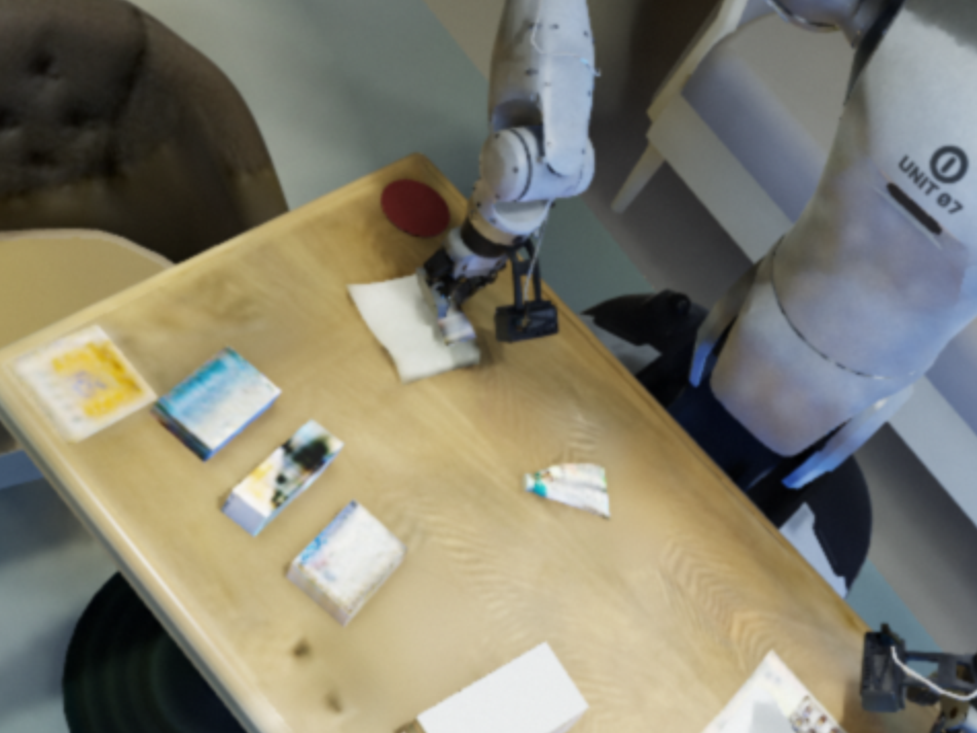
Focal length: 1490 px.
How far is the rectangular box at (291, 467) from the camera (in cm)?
145.6
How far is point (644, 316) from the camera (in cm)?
235.9
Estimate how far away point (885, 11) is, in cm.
146.2
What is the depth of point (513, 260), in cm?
157.9
